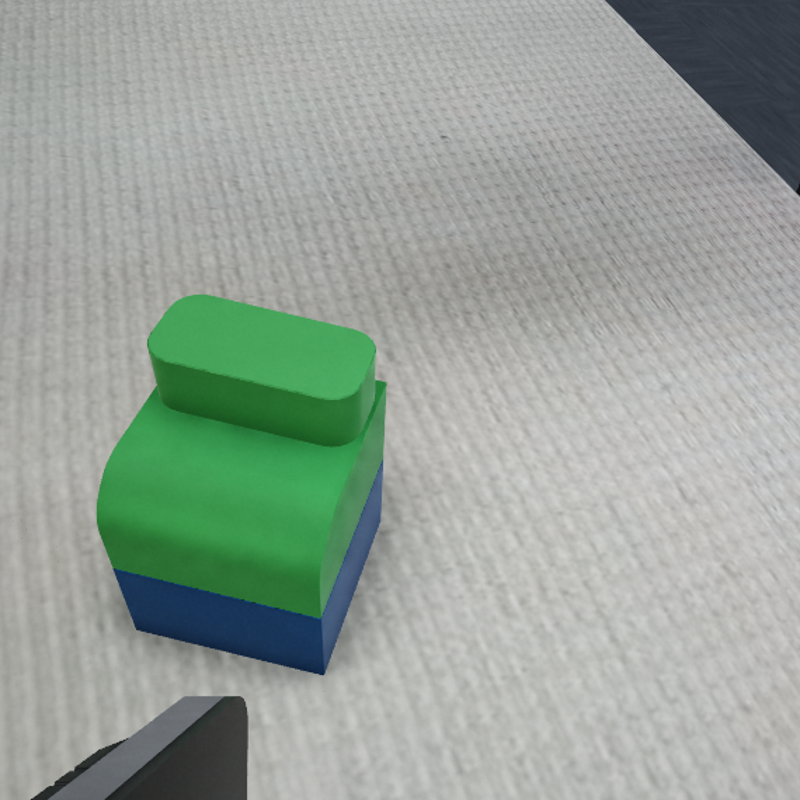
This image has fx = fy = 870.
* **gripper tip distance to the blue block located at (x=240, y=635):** 0.18 metres
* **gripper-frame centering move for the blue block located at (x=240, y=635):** left: 0.09 metres, down: 0.02 metres
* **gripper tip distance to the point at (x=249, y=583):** 0.15 metres
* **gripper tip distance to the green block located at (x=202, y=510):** 0.15 metres
